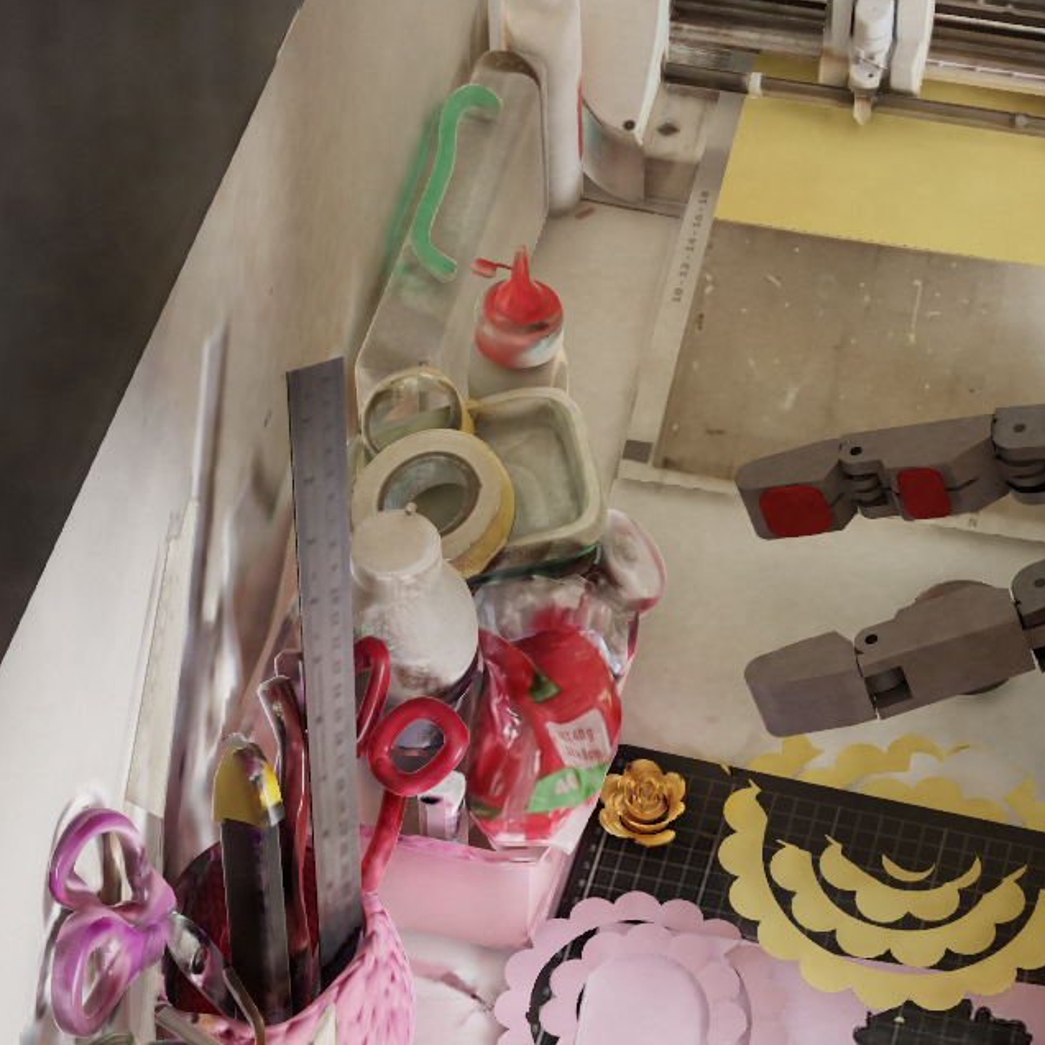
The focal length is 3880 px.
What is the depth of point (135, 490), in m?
1.550
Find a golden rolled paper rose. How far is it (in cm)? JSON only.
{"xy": [651, 794], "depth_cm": 179.8}
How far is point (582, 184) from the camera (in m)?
2.082
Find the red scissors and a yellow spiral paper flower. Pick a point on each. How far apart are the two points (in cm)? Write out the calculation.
Red scissors: pixel (398, 720), depth ≈ 166.4 cm
Yellow spiral paper flower: pixel (876, 986), depth ≈ 174.6 cm
Difference in the image plane ≈ 24.5 cm
Depth difference = 174.6 − 166.4 = 8.2 cm
Distance = √(difference in the image plane² + depth difference²) = √(24.5² + 8.2²) = 25.8 cm
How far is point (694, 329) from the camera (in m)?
1.995
